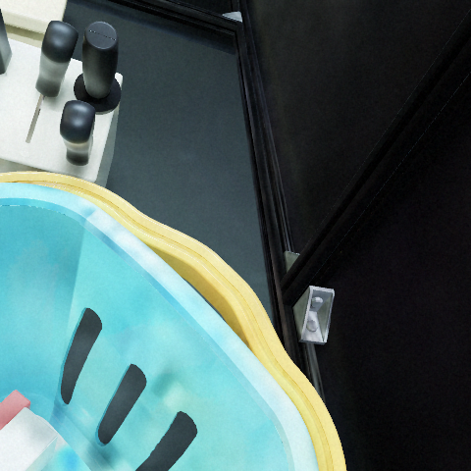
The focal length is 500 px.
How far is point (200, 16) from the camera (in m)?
0.631
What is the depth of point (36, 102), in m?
0.251
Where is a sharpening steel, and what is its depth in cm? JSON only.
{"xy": [96, 33], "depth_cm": 21.0}
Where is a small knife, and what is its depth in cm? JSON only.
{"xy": [77, 142], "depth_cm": 20.5}
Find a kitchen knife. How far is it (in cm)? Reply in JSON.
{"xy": [53, 48], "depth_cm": 20.5}
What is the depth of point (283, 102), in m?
0.506
